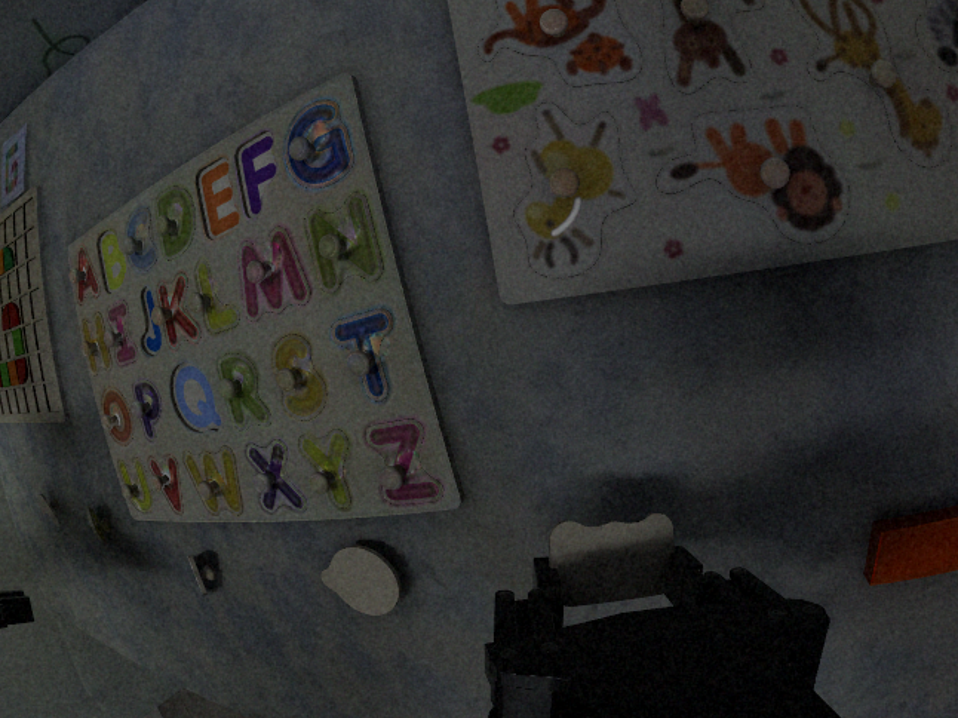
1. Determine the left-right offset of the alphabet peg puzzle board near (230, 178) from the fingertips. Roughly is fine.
8 inches to the left.
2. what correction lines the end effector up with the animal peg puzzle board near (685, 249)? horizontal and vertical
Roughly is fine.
1 inch to the right, 5 inches up.
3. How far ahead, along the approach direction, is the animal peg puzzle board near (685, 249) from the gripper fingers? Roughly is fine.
1 inch.
